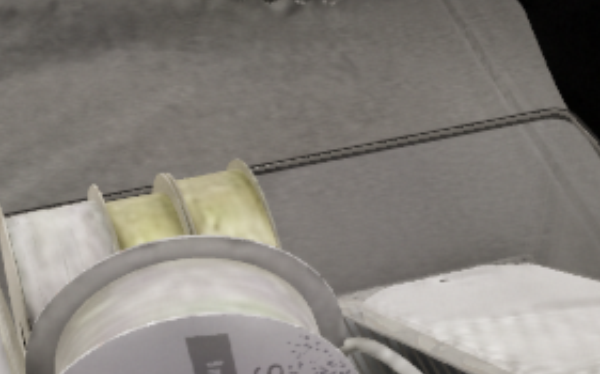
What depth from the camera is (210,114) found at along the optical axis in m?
0.584

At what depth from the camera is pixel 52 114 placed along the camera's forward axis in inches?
23.04

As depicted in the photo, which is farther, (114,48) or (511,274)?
(114,48)

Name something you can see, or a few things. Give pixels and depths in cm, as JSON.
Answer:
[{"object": "white block", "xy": [487, 321], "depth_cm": 40.9}]

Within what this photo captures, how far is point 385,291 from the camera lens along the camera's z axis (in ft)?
1.533

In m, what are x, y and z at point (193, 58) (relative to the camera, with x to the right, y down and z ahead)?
(-0.047, -0.056, 0.625)

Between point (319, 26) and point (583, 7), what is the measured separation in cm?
64.2

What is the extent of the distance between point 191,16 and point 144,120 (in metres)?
0.091

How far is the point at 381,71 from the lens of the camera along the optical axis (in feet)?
1.997

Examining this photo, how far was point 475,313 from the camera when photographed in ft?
1.382

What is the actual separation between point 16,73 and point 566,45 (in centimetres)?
66.1

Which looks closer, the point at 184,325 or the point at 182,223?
the point at 184,325

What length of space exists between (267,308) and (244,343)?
13 mm

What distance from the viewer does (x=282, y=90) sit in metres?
0.598

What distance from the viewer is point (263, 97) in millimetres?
594

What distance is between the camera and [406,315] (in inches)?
17.00

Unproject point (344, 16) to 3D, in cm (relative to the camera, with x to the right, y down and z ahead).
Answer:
(2.0, -7.7, 64.9)
